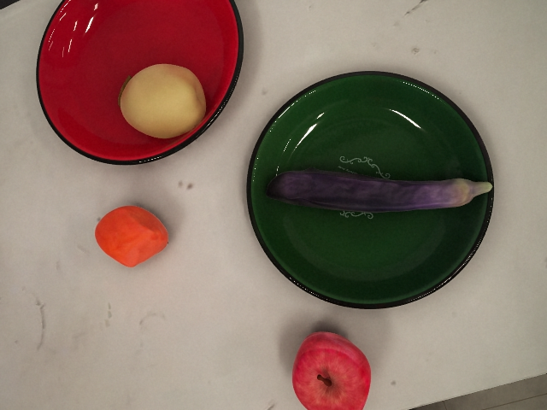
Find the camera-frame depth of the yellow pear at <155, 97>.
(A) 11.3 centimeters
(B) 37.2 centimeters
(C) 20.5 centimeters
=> B
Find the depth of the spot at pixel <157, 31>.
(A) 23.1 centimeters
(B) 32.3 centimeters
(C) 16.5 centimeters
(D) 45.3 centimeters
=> D
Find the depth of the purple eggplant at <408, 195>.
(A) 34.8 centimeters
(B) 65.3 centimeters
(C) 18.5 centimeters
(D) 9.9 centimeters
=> A
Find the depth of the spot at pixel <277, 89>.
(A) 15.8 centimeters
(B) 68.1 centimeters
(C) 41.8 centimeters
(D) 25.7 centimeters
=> C
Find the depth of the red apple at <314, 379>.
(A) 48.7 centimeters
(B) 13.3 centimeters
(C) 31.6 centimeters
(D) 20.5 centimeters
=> C
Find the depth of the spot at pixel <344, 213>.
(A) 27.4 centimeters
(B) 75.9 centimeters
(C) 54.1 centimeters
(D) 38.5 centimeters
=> D
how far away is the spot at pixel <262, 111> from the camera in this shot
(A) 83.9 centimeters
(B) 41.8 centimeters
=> B
